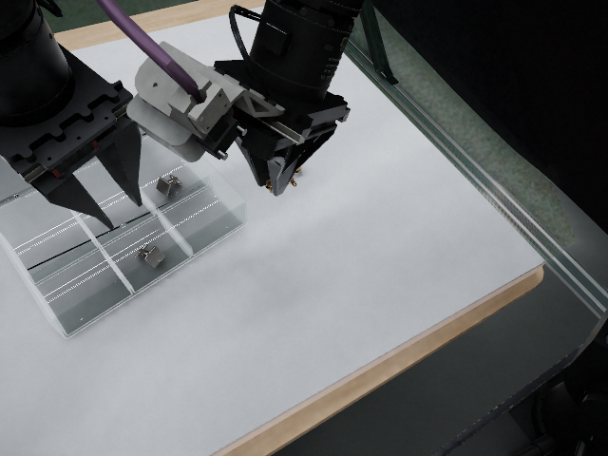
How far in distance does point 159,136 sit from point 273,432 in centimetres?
25.2

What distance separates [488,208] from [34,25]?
425mm

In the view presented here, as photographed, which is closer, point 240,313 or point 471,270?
point 240,313

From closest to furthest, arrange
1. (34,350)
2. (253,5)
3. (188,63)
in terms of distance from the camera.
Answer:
(188,63) < (34,350) < (253,5)

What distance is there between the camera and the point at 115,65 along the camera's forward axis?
0.573 metres

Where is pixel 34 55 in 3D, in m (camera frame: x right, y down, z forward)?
(-0.138, -0.089, 0.240)

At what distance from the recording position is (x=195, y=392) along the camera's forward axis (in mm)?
362

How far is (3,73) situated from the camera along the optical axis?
0.234 m

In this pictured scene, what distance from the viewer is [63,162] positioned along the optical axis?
27.1 cm

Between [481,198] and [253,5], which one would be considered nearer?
[481,198]

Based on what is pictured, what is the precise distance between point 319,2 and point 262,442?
31.7cm

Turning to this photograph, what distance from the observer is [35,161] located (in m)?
0.263

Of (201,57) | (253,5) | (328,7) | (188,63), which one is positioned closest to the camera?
(188,63)

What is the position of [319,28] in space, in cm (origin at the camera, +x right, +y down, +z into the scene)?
(0.9, -11.7, 27.4)

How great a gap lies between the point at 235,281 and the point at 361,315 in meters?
0.116

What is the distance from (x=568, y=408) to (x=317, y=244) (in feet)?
0.780

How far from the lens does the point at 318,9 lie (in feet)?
0.878

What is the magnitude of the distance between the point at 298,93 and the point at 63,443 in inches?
11.69

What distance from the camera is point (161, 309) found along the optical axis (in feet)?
1.309

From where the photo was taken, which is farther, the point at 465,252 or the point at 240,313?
the point at 465,252

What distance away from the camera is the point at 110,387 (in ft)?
1.181

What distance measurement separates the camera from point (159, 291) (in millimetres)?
408

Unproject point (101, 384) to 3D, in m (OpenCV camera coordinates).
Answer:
(-0.157, 0.121, 0.360)
